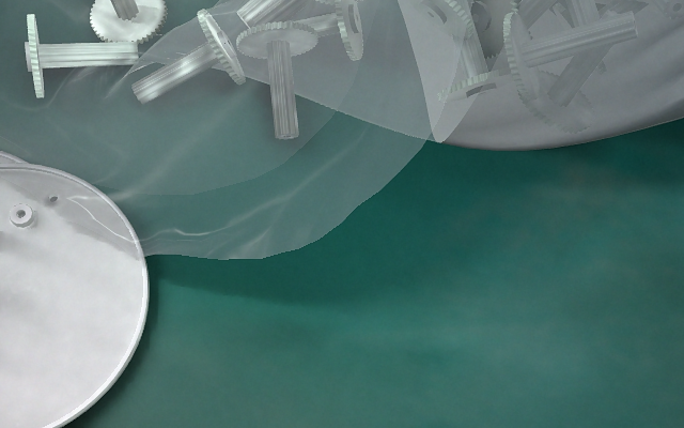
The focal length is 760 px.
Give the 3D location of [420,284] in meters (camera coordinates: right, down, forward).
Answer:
(0.018, 0.016, 0.178)

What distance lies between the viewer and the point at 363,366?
0.558ft

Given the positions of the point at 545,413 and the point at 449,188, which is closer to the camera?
the point at 545,413

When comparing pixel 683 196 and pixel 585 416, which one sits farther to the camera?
pixel 683 196

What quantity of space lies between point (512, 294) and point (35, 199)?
115mm

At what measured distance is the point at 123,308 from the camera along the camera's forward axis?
0.569 ft

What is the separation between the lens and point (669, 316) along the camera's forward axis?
0.568 ft

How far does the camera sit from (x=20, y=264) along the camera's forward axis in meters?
0.174

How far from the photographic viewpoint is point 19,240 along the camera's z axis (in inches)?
6.94

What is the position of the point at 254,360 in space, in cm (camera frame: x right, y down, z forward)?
(-2.0, 3.3, 17.1)

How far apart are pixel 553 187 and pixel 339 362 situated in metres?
0.068

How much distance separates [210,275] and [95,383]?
0.035 meters

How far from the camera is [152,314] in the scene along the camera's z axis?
176 millimetres

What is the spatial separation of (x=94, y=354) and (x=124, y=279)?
0.060 ft

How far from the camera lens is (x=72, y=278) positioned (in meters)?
0.175

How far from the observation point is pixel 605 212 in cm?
18.4

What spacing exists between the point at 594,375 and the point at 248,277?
8.2 cm

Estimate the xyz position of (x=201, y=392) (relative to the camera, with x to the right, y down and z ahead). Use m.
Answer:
(-0.031, 0.040, 0.169)

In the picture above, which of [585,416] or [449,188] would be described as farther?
[449,188]

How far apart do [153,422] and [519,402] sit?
3.16 inches

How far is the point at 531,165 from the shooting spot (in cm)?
19.0
